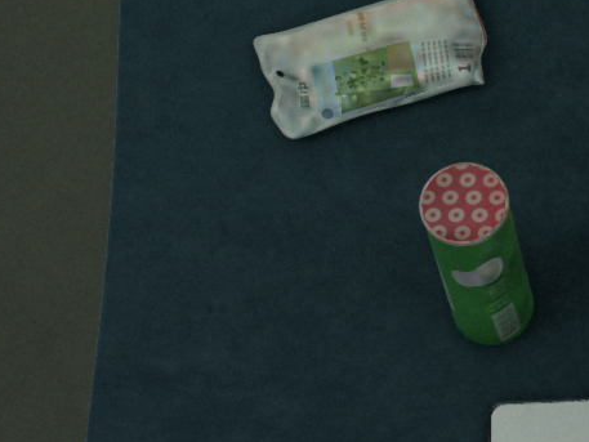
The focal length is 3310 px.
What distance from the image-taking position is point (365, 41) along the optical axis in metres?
2.817

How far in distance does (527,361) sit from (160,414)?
0.308 metres

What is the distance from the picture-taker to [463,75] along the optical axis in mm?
2793

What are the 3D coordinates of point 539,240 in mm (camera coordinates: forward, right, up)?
(2746, 203, -16)

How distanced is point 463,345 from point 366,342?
8.1cm

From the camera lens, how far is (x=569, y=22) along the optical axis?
9.272 feet

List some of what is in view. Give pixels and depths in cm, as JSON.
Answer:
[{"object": "white tissue packet", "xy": [321, 75], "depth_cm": 281.0}, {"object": "green chips can", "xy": [505, 306], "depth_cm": 265.3}]

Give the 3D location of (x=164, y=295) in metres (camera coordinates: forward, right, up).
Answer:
(2.788, -0.110, -0.063)

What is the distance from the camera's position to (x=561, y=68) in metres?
2.809

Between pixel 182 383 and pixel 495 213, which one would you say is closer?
pixel 495 213

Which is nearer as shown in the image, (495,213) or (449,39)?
(495,213)

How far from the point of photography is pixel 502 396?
2694 mm

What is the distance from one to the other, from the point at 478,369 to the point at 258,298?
0.656 ft

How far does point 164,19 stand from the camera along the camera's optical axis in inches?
114.15

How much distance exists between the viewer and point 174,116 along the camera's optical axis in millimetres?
2857

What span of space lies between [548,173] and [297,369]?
26.8 cm

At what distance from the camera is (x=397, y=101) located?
110.31 inches
